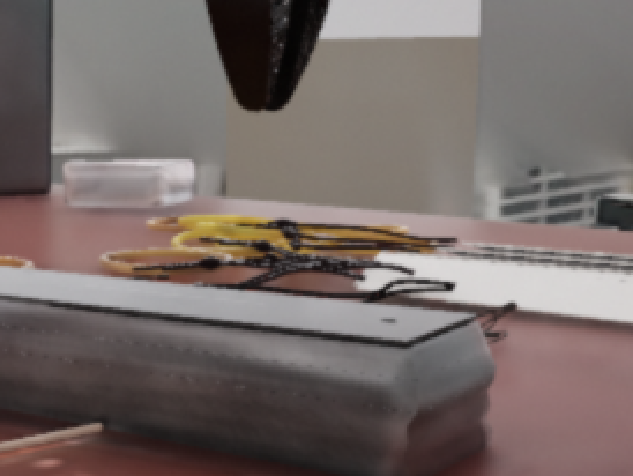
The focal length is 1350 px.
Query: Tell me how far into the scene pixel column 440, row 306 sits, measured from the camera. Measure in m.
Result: 0.376 meters
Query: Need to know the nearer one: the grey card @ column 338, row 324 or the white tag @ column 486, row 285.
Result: the grey card
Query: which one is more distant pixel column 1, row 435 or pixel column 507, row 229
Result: pixel column 507, row 229
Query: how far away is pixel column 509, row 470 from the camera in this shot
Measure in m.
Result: 0.211 meters
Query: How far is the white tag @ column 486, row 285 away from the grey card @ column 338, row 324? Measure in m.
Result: 0.171 meters
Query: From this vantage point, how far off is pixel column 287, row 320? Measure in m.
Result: 0.217 meters
